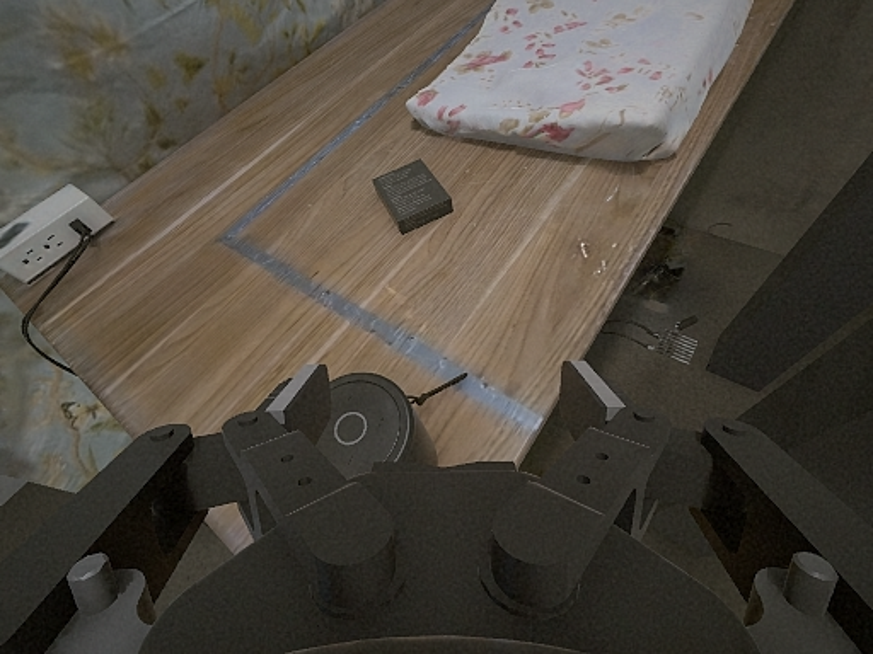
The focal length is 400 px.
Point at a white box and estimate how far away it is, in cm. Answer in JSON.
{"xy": [23, 259], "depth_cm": 52.9}
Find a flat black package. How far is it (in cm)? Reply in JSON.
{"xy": [432, 201], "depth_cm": 46.8}
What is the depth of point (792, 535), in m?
0.07
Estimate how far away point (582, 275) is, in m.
0.41
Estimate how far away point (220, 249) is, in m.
0.52
